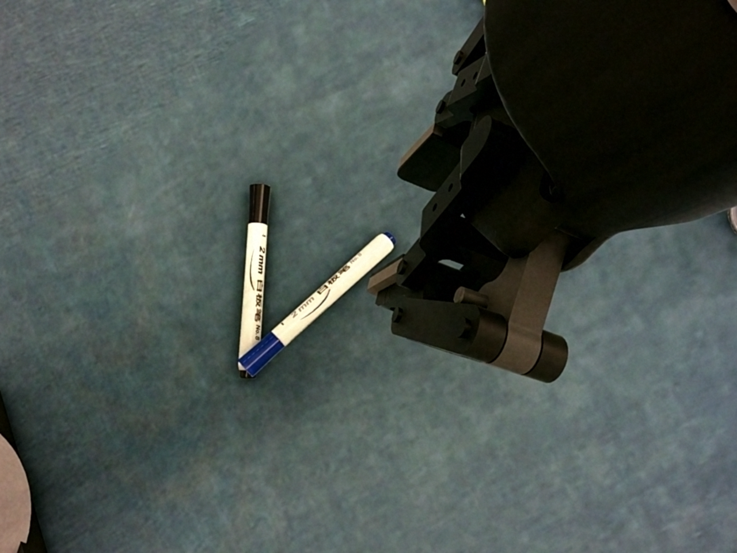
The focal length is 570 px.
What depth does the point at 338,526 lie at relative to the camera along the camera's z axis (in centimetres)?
40.9

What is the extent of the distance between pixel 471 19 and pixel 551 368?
0.42m

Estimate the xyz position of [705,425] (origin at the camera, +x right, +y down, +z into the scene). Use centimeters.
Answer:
(25.2, 11.2, 42.9)

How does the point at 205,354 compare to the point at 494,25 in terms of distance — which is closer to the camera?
the point at 494,25

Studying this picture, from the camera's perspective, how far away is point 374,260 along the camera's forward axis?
0.42 meters

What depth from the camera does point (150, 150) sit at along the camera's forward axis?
0.45 metres

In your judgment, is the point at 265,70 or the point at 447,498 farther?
the point at 265,70

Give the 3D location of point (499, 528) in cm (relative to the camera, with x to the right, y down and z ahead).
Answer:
(9.4, 18.1, 41.2)

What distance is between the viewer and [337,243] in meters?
0.44

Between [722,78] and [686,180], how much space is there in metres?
0.02

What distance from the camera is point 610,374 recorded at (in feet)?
1.42

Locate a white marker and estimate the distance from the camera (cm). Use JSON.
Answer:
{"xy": [287, 335], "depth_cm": 40.4}

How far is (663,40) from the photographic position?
82 mm

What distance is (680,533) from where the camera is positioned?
416mm

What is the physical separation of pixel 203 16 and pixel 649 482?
50.1 cm

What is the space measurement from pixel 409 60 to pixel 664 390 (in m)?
0.33

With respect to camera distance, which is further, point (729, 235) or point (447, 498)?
point (729, 235)

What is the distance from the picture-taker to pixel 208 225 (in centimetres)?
44.1
